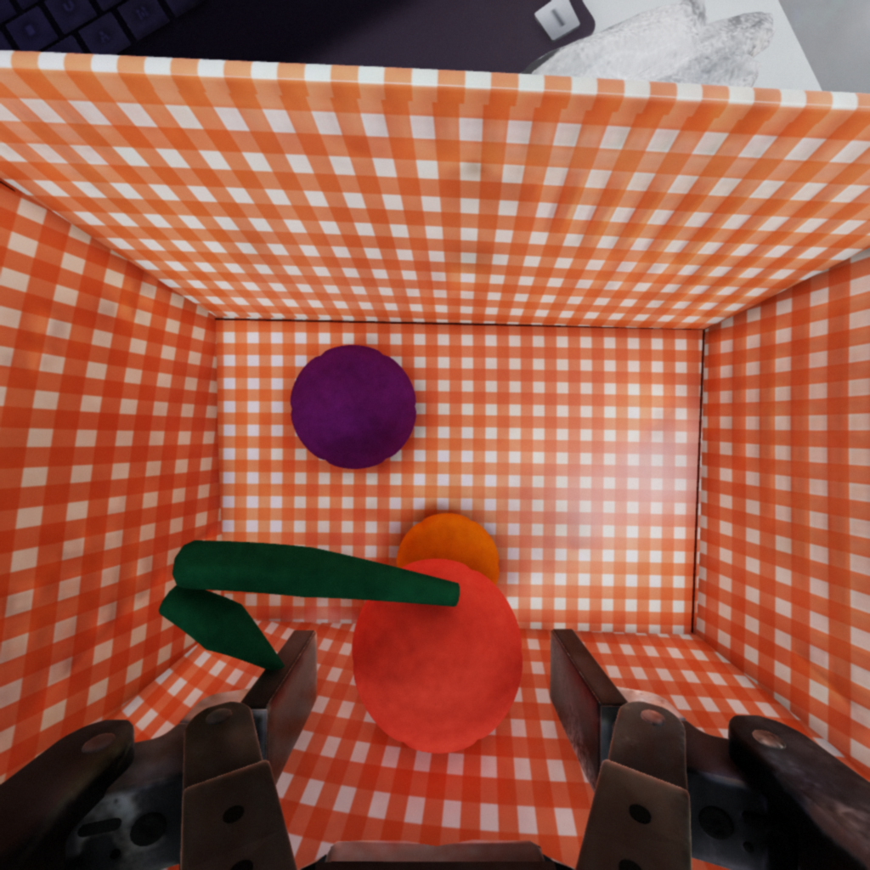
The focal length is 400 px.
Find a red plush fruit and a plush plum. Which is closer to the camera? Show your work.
Red plush fruit: at (462, 628), depth ≈ 10.5 cm
Plush plum: at (353, 408), depth ≈ 14.0 cm
Comparison: 10.5 < 14.0
Closer: red plush fruit
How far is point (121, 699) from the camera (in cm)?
12.9
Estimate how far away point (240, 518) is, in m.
0.17
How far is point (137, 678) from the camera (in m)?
0.14
